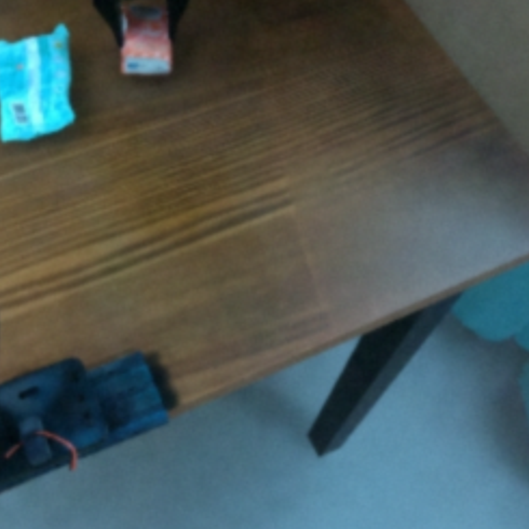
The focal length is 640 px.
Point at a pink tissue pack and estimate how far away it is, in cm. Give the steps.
Location: (143, 33)
Endpoints: (145, 4), (145, 75)
Size in the image = 75 - 4 = 71 px
True size ≈ 7.3 cm
Depth = focal length × true size / size in the image = 640 × 7.3 / 71 = 65.8 cm
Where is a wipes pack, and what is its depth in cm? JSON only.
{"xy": [22, 85], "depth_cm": 63.4}
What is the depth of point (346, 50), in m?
0.674
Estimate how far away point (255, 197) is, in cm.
60.0
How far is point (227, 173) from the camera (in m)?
0.613
